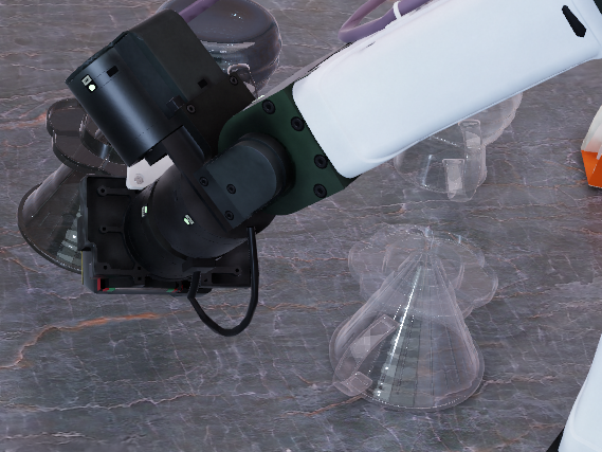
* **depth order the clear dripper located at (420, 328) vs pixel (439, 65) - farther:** The clear dripper located at (420, 328)
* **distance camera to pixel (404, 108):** 74.9 cm
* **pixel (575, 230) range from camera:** 124.3 cm
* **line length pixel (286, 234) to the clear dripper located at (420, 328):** 18.7 cm
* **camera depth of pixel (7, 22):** 140.8 cm
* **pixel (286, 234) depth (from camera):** 119.9 cm
